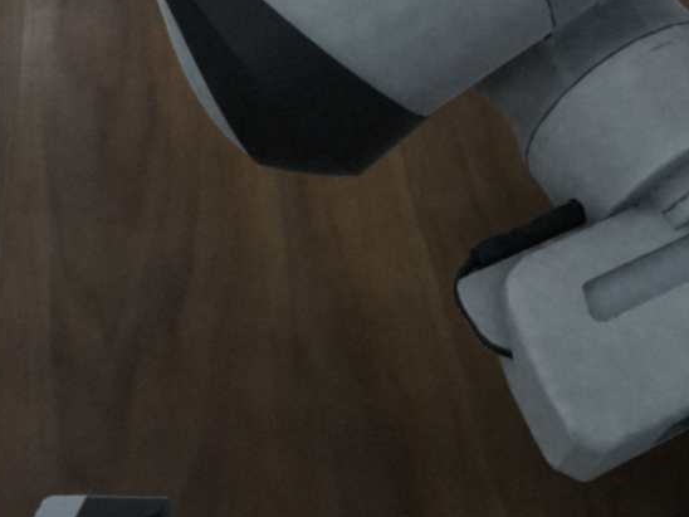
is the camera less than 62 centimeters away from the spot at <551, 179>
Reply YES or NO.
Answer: YES
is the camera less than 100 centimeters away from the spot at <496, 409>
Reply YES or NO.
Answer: YES
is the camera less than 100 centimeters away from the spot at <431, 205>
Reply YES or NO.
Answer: YES
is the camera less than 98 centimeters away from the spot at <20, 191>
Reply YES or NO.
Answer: YES
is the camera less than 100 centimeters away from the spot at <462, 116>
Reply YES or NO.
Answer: YES
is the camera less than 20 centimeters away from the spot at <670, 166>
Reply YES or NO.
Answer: NO
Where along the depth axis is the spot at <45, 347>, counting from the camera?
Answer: About 48.5 centimeters from the camera.
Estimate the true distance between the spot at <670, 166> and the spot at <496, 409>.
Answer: I'd say 14.9 centimeters.
